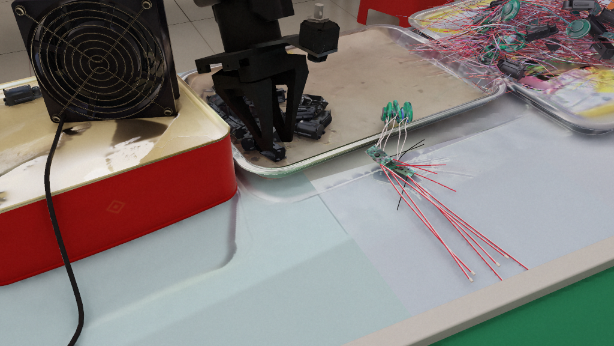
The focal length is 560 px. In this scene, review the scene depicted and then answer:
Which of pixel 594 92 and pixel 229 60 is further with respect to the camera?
pixel 594 92

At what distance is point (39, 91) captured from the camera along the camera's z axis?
57.8 cm

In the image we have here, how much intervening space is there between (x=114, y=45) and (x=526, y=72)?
1.637ft

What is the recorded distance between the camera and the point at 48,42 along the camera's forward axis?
1.588 feet

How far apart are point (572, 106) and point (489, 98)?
99mm

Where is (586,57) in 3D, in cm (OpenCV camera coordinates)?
(36.0, -14.8, 71.6)

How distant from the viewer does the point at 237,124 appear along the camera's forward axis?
0.607 meters

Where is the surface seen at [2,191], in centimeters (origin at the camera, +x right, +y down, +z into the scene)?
(-24.6, 1.5, 44.9)

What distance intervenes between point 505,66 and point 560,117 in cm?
10.3

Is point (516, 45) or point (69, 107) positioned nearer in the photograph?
point (69, 107)

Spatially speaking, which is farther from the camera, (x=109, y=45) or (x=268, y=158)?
(x=268, y=158)

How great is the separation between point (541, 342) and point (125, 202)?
342 mm

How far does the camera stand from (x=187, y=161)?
1.591 ft

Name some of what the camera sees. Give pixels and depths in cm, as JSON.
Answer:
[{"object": "steel tray", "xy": [361, 145], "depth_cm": 56.8}, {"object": "red tin box", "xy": [175, 181], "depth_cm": 48.8}]

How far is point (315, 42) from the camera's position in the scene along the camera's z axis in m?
0.460

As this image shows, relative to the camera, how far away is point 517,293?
16.34 inches

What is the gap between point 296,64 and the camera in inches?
21.00

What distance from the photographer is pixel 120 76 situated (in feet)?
1.681
